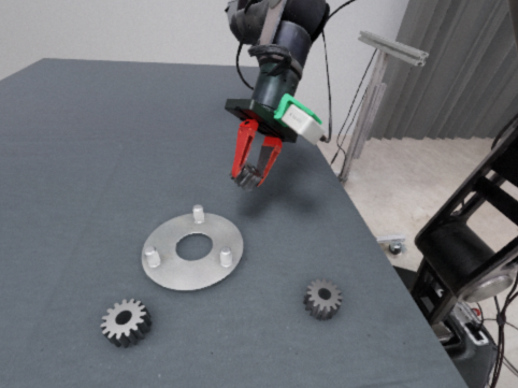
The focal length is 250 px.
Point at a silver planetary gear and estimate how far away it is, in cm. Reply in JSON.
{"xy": [249, 182], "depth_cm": 34.5}
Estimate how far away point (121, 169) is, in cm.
48.3
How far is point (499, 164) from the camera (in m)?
0.485
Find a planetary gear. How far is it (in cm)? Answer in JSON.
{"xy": [327, 296], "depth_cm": 30.3}
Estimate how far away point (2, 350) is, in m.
0.248
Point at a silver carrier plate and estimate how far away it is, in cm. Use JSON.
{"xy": [160, 252], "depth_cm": 33.9}
